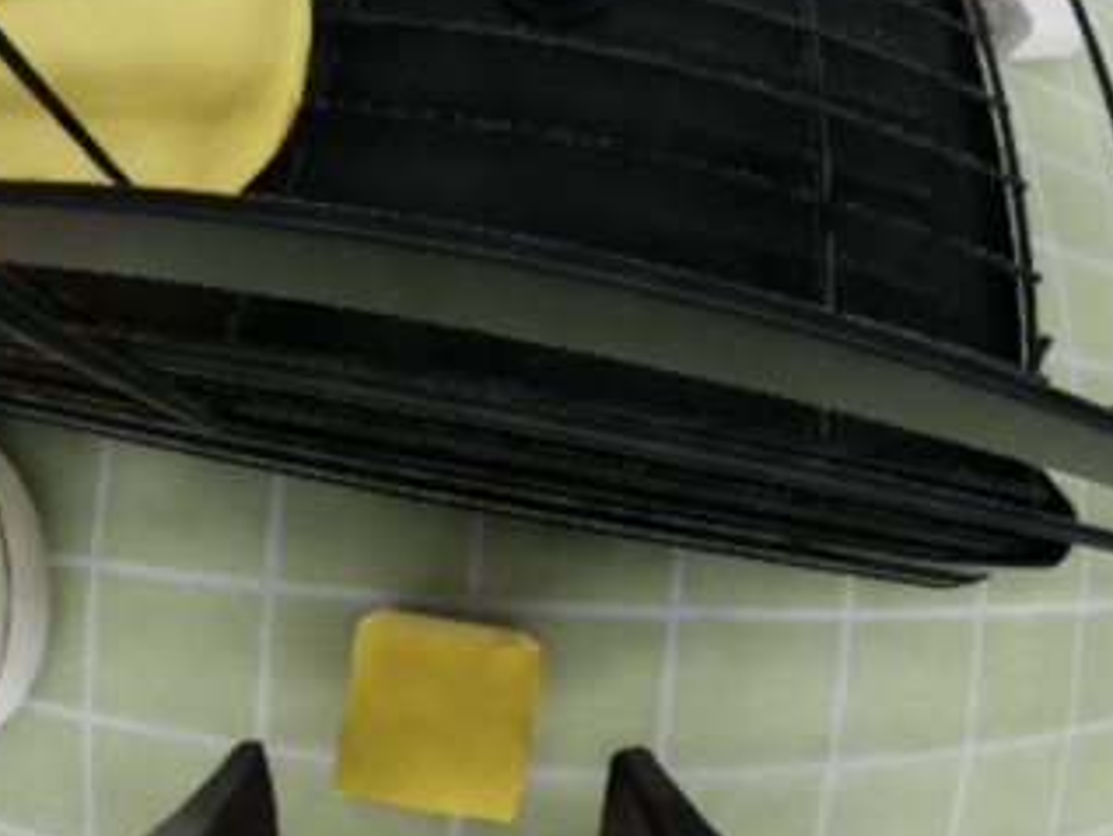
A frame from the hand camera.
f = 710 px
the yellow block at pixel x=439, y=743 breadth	34 mm.
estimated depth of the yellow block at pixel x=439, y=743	122 mm.
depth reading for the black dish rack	39 mm.
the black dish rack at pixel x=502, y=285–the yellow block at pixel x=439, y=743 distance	103 mm.
